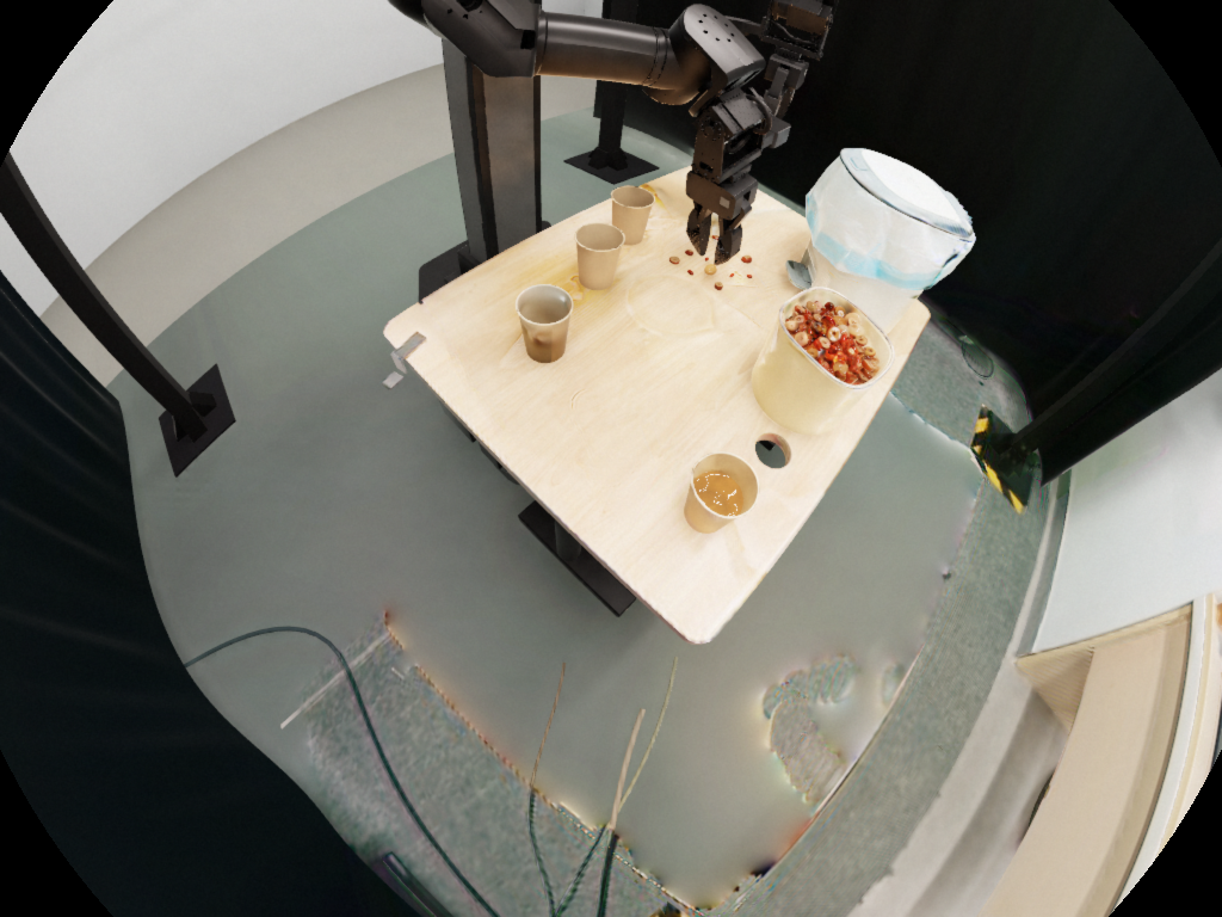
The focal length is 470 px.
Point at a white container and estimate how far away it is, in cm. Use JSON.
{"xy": [841, 204], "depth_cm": 52.4}
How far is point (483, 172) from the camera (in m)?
0.72
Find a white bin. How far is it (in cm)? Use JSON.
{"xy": [906, 189], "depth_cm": 47.7}
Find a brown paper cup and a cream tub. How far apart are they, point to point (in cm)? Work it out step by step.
Brown paper cup: at (547, 345), depth ≈ 55.9 cm
Cream tub: at (792, 398), depth ≈ 53.0 cm
Difference in the image plane ≈ 30.5 cm
Depth difference = 55.9 - 53.0 = 2.9 cm
Straight-line distance = sqrt(difference in the image plane^2 + depth difference^2) = sqrt(30.5^2 + 2.9^2) = 30.6 cm
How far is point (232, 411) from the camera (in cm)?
115.5
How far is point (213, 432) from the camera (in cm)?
111.1
